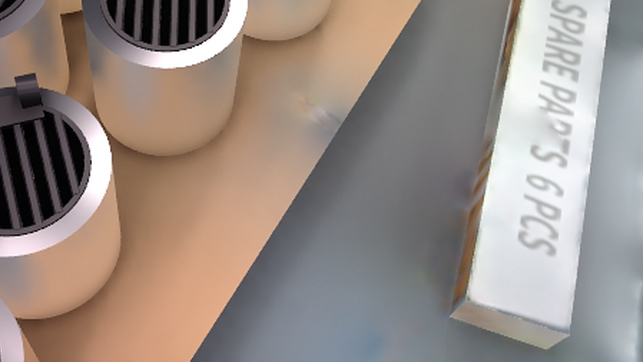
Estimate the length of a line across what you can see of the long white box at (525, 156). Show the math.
Physical size ≈ 7.8 cm
Edge pixels: (481, 148), (589, 169)
Apparent size = √((589 - 481)² + (169 - 148)²) = 110 px
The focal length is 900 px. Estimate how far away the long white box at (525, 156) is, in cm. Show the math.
Depth = focal length × physical size / apparent size = 900 × 7.8 / 110 = 63.8 cm
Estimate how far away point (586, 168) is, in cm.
62.7
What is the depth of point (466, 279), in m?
0.579
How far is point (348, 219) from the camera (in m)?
0.617
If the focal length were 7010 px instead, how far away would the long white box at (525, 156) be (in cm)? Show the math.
Depth = focal length × physical size / apparent size = 7010 × 7.8 / 110 = 497.1 cm
